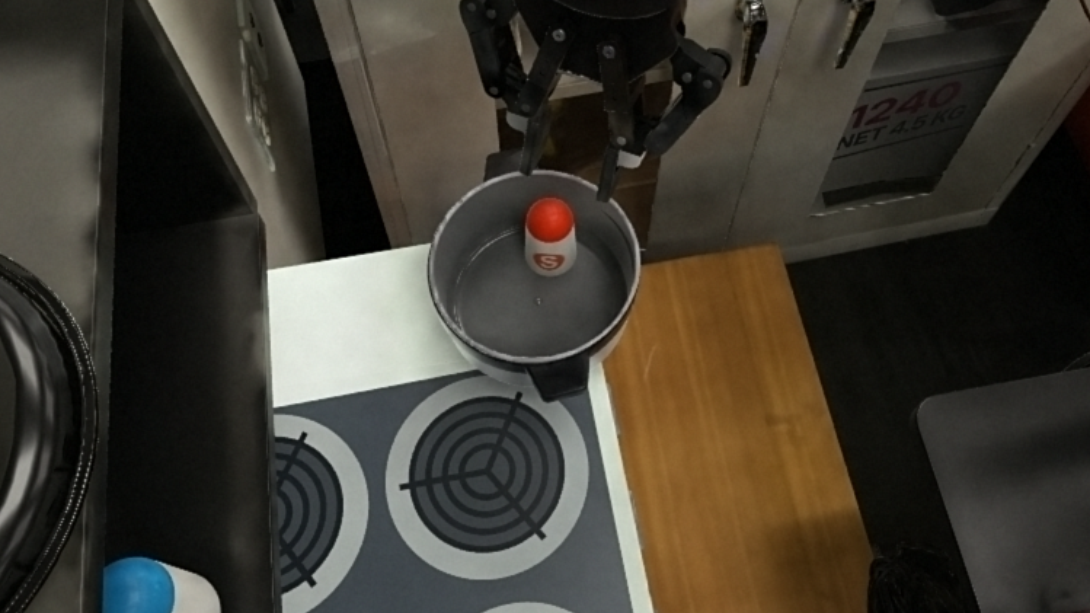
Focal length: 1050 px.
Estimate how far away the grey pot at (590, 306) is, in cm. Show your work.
Real size ≈ 13.1 cm
Edge pixels: (482, 372), (582, 179)
Size in pixels = √((582 - 482)² + (372 - 179)²) = 217 px
Distance from the camera = focal length × real size / size in pixels = 1050 × 13.1 / 217 = 63.4 cm
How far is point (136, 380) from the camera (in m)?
0.43
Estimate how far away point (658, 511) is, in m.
1.13
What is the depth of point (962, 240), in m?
1.66
